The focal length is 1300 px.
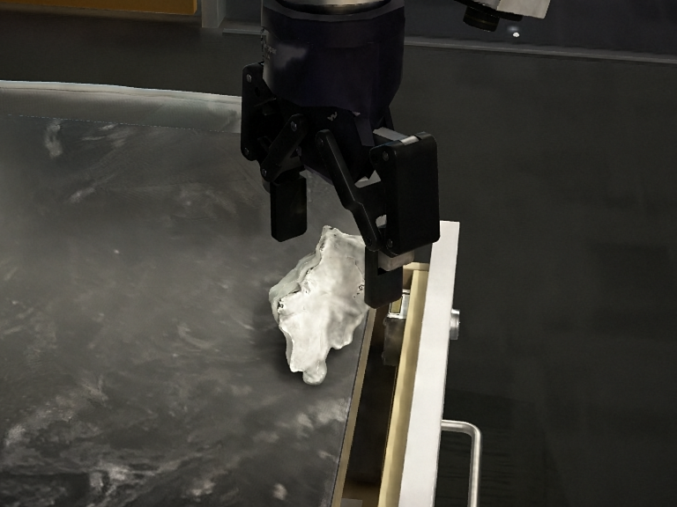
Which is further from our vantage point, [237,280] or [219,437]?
[237,280]

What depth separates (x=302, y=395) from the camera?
0.715 m

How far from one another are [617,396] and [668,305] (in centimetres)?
32.6

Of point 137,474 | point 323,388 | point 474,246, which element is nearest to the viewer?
point 137,474

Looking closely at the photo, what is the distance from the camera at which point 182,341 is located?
0.758 m

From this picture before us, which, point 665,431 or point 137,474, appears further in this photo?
point 665,431

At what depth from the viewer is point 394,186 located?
0.645 m

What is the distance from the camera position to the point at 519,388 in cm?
219.5

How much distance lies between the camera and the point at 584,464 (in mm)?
2026

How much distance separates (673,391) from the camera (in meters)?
2.200

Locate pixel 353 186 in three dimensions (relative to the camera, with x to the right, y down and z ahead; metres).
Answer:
(0.008, -0.035, 0.676)

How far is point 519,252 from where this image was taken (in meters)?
2.595

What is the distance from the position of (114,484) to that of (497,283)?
1.887m

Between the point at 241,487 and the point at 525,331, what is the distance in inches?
68.59

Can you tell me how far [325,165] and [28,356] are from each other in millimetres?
207

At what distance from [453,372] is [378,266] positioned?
1.563m

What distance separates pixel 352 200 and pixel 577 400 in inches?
61.87

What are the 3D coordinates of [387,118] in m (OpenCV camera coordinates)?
(0.025, -0.069, 0.668)

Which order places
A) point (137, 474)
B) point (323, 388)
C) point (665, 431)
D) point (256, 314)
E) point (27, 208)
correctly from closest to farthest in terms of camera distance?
point (137, 474) < point (323, 388) < point (256, 314) < point (27, 208) < point (665, 431)

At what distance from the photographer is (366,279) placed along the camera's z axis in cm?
69.7

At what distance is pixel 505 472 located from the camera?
2.004 meters

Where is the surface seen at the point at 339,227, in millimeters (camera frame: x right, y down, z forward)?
(1, -18, 881)
